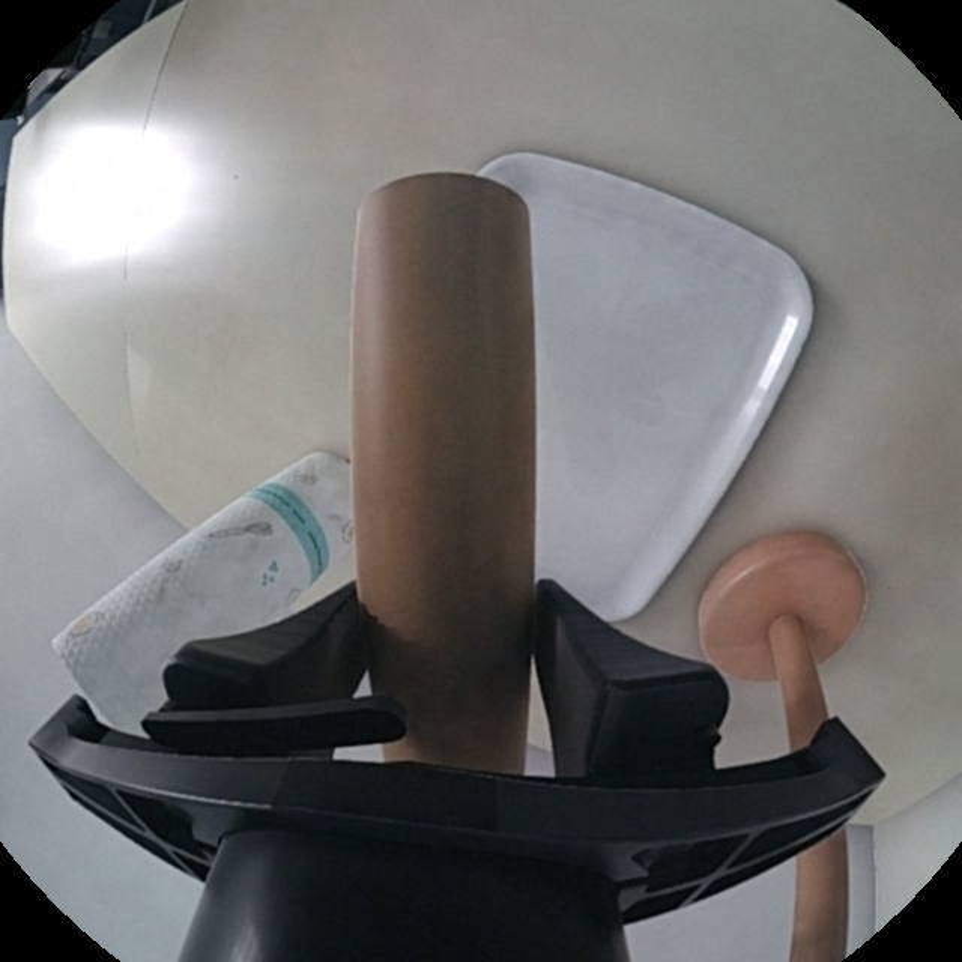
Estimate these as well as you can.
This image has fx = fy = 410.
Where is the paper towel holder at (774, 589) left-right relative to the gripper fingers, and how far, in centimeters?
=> right: 19.4 cm
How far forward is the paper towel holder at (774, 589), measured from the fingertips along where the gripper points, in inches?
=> about 2.9 in
